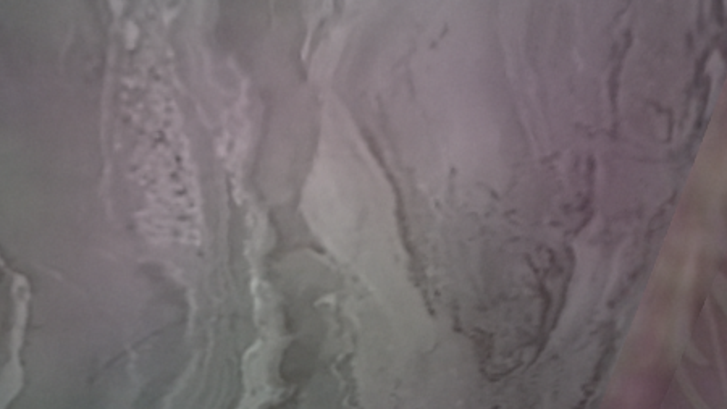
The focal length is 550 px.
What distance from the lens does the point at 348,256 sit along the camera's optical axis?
15.2 cm

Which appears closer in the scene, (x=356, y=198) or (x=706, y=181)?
(x=356, y=198)

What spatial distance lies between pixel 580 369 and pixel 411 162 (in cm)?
12.5

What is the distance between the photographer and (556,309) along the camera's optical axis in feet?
0.654

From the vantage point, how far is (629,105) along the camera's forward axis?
17.2cm

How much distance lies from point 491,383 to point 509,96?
10.5cm

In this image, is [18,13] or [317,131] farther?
[317,131]

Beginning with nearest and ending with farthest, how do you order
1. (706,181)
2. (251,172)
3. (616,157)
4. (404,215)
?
1. (251,172)
2. (404,215)
3. (616,157)
4. (706,181)

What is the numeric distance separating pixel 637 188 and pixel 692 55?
0.144 ft

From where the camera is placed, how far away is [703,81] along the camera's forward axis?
0.182m

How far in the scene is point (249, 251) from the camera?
0.452 feet

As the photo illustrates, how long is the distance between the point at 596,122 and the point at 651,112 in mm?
22

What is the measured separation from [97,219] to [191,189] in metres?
0.021

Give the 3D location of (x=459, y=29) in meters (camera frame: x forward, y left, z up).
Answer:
(0.137, -0.024, 0.043)

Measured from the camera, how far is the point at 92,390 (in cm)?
13.6

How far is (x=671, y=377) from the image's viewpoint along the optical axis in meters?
0.253

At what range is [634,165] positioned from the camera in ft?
0.606

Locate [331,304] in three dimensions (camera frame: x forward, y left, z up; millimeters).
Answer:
(156, 9, -28)

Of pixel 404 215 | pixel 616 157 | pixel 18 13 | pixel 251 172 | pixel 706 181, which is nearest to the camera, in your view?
pixel 18 13

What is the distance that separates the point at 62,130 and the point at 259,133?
0.136 ft

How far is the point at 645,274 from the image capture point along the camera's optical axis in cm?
21.2

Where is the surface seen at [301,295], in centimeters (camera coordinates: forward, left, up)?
(15.0, 1.7, -2.4)

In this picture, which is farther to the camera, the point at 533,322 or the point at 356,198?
the point at 533,322
